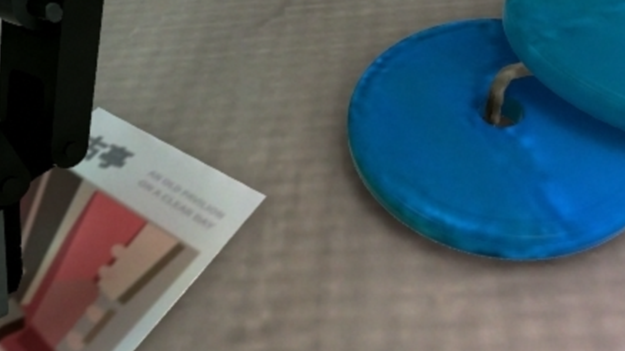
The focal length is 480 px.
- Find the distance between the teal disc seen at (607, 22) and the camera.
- ~6.8 inches
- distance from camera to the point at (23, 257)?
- ~6.7 inches
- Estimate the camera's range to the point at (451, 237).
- ~5.7 inches
